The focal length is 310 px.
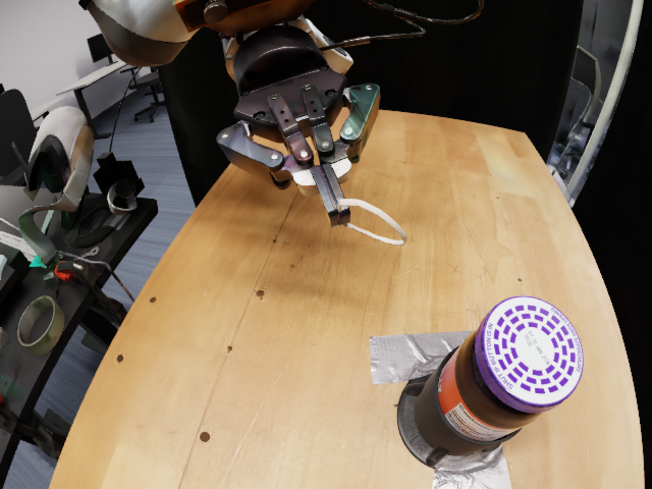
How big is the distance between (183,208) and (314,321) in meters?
1.790

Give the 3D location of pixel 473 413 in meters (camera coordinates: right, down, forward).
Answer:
(0.081, 0.093, 0.142)

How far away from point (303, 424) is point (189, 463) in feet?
0.348

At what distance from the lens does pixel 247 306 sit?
0.316 m

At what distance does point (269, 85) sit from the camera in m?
0.220

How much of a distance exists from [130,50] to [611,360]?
60.7cm

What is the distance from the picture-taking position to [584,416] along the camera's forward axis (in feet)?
0.656

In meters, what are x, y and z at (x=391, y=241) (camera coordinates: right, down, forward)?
(0.044, -0.002, 0.205)

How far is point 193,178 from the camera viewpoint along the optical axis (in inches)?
36.25

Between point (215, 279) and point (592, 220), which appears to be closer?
point (215, 279)

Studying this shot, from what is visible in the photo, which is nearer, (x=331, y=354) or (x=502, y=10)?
(x=331, y=354)

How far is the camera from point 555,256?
343mm

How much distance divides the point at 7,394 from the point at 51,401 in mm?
1225

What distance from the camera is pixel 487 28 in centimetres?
49.8

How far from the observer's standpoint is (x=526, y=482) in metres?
0.172

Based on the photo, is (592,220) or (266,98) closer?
(266,98)

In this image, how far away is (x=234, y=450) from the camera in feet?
0.701
